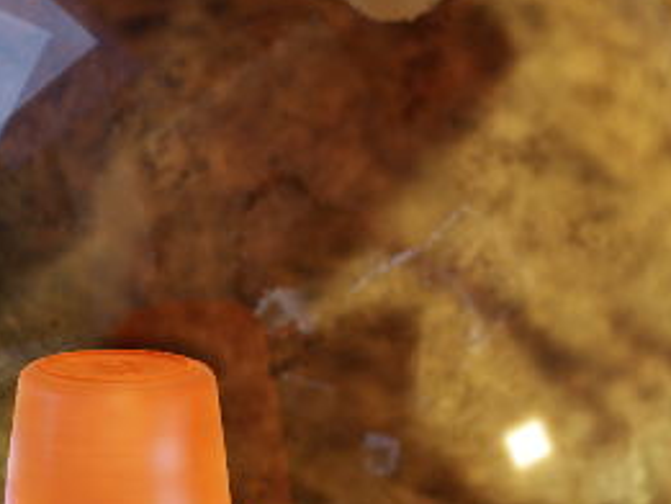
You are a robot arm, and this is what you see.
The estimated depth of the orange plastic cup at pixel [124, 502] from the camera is 137 millimetres.
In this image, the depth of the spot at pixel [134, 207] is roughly 189 millimetres.
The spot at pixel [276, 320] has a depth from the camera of 188 millimetres.
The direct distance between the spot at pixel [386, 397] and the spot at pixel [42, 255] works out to 125 millimetres.
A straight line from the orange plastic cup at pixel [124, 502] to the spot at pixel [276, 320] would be 73 millimetres long.
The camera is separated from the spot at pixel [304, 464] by 194 millimetres.
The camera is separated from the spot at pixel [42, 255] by 196 millimetres.
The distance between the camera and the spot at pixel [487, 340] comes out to 182 millimetres.
